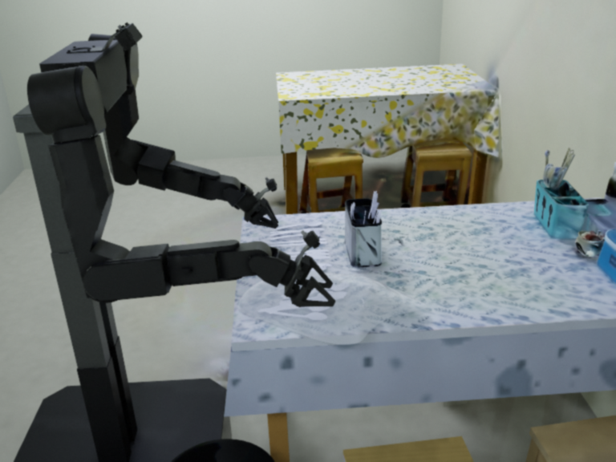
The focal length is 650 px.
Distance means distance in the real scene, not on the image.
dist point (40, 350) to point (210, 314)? ~0.74 m.
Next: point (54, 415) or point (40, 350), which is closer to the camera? Point (54, 415).
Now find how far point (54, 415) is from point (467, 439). ~1.38 m.
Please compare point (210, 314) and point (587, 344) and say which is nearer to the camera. Point (587, 344).
